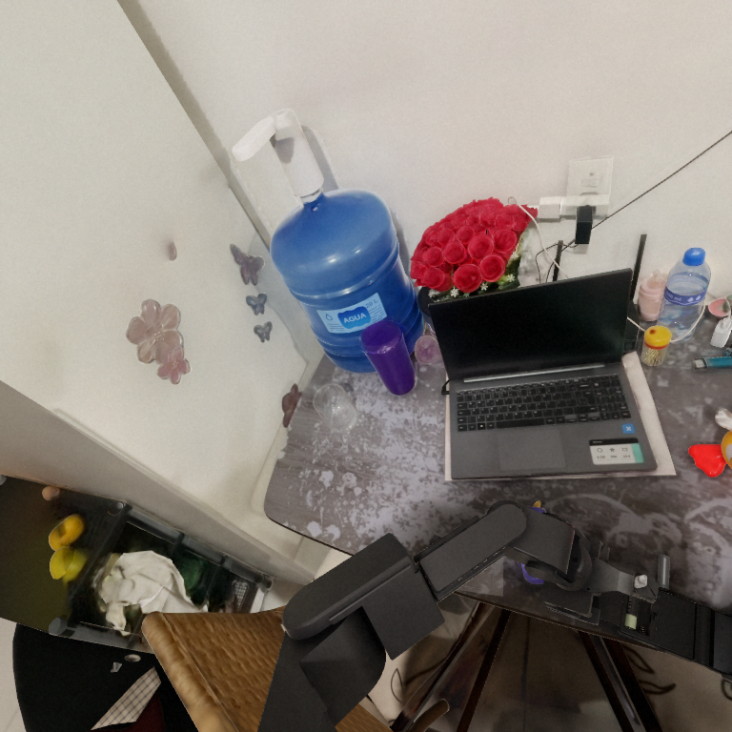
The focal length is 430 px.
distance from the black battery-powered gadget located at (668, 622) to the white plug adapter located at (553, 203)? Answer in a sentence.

The 3D distance between the black battery-powered gadget located at (668, 622) and the white plug adapter located at (553, 203) comes to 708 mm.

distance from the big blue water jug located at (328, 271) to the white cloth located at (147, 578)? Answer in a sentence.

The 3D distance between the big blue water jug located at (328, 271) and the white cloth located at (147, 578) comes to 972 mm.

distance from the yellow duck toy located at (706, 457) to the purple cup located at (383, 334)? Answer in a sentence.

The 3D distance between the yellow duck toy located at (706, 457) and the purple cup located at (383, 334) comes to 634 mm.

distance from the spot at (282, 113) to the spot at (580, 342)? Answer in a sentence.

The 3D distance between the spot at (282, 113) and the spot at (580, 342) comes to 709 mm.

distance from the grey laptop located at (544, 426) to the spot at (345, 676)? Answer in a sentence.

The 3D distance between the grey laptop located at (544, 426) and the spot at (345, 676) comes to 580 mm.

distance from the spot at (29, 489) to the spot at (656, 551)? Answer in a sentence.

The 3D distance between the spot at (29, 489) and the spot at (656, 551) comes to 1569 mm.

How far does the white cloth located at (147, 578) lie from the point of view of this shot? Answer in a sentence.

Looking through the camera, the white cloth located at (147, 578) is about 1170 mm away.

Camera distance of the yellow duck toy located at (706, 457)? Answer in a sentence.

The depth of the yellow duck toy located at (706, 457) is 725 mm.

